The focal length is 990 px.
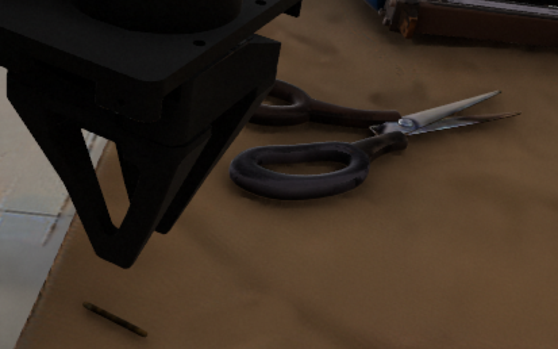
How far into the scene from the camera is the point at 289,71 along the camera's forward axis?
1.932 ft

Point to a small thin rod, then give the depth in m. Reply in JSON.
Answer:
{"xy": [89, 306], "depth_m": 0.390}

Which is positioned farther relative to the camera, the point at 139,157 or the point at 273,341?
the point at 273,341

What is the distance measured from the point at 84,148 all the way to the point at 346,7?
37.3cm

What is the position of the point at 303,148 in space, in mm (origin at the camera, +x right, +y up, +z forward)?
(12, 13, 500)

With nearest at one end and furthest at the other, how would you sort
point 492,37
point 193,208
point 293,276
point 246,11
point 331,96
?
point 246,11, point 293,276, point 193,208, point 331,96, point 492,37

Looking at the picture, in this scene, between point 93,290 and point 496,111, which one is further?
point 496,111

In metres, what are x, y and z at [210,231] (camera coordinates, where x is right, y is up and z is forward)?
(-0.031, -0.026, 0.447)

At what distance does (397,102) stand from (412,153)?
0.181 feet

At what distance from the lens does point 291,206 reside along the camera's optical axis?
0.473 m

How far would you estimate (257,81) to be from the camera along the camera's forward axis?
333 millimetres

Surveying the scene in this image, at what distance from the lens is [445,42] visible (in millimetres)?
655

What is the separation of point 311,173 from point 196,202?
0.219ft

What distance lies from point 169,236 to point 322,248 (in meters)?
0.070

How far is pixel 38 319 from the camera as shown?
1.260 feet

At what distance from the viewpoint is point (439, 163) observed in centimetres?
52.7

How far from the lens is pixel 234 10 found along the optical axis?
0.307 metres

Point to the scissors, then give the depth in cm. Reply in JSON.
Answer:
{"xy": [250, 175], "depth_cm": 47.3}

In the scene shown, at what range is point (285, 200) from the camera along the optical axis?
47.3 centimetres
